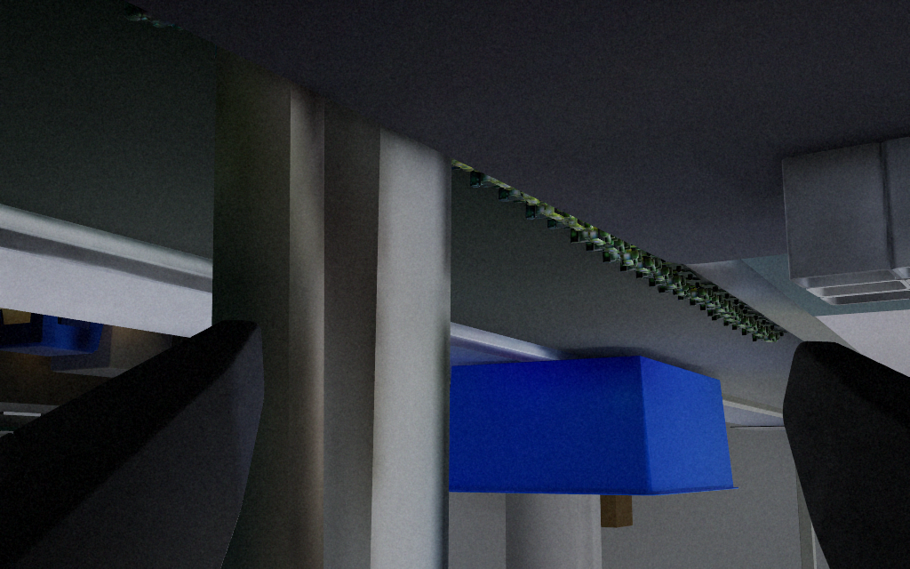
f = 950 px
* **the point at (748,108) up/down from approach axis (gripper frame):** Down 25 millimeters.
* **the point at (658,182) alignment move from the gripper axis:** Right 76 millimeters; down 75 millimeters.
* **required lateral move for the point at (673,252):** Right.
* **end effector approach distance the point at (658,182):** 285 millimeters.
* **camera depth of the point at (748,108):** 315 millimeters.
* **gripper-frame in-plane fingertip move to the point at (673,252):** Right 111 millimeters; down 153 millimeters.
